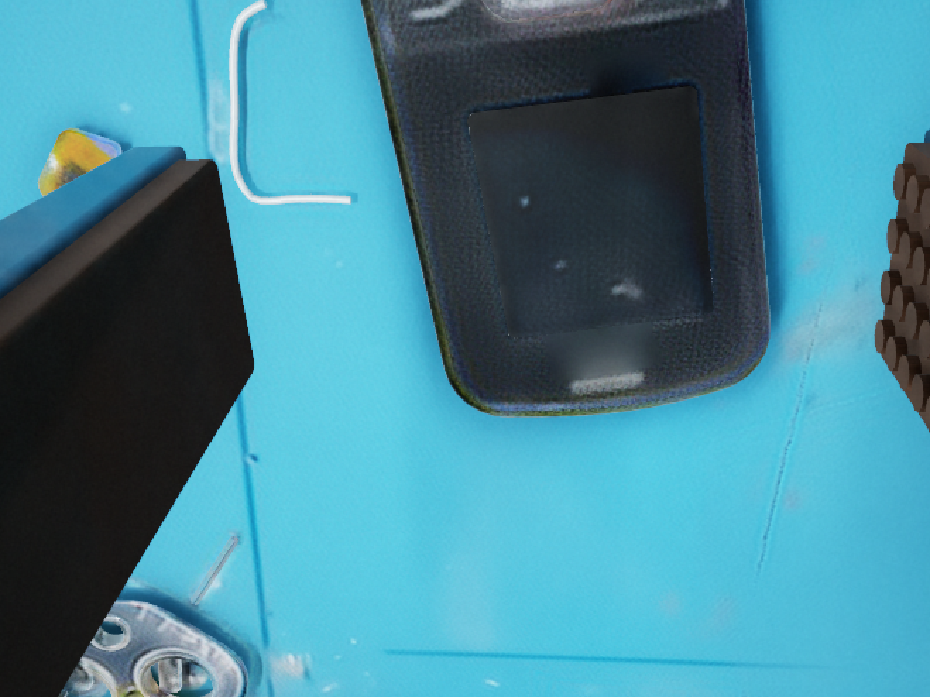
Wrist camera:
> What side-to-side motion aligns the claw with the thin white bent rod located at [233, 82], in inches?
left 1.6
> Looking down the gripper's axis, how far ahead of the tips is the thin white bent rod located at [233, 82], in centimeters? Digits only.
4.3
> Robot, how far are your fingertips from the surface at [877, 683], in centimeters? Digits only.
12.1
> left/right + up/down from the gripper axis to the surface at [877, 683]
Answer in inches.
right 2.2, down 3.8
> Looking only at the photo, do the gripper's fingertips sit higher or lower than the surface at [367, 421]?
higher
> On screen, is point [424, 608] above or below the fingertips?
below
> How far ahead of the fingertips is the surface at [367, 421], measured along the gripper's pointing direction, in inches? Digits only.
1.8
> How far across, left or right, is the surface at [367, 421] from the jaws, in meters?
left 0.030
